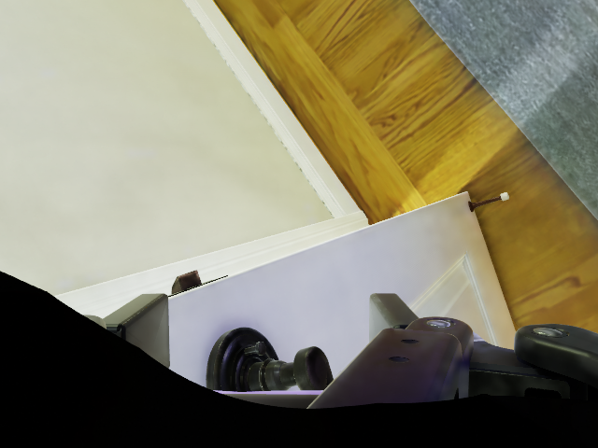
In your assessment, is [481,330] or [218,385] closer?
[218,385]

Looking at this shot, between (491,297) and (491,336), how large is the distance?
0.101m

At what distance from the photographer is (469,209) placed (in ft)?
3.426

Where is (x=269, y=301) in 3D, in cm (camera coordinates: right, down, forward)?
(-2.0, 5.3, 34.5)

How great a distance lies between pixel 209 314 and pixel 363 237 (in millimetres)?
258

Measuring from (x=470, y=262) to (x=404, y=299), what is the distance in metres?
0.388

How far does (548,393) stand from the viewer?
0.274 feet

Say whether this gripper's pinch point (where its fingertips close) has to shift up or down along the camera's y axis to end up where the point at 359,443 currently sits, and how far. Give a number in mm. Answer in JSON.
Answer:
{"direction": "up", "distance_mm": 22}

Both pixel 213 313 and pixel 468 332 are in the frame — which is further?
pixel 213 313

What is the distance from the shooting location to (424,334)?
71mm

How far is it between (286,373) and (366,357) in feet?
0.739

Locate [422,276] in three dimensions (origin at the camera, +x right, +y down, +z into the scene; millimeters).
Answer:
(160, 68, 644)

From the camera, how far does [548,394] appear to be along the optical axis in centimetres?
8.4

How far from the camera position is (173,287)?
11.71 inches

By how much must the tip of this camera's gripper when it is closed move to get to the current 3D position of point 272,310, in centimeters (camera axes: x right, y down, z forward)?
(-1.0, 3.1, 20.0)

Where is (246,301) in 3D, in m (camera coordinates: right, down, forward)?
(-0.034, 0.050, 0.323)

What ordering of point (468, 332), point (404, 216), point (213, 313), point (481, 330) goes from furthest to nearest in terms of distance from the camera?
1. point (481, 330)
2. point (404, 216)
3. point (213, 313)
4. point (468, 332)

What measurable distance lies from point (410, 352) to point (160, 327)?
0.084 meters

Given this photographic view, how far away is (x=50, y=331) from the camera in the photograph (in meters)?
0.017

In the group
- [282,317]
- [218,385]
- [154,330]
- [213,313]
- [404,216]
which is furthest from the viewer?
[404,216]

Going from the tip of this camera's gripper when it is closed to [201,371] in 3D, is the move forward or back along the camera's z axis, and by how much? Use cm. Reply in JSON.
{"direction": "forward", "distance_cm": 12.8}

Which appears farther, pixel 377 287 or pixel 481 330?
pixel 481 330

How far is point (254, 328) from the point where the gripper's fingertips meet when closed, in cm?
18.3

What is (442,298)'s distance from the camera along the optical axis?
0.713 meters

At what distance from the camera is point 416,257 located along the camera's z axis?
2.119ft

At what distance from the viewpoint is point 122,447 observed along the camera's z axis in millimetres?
17
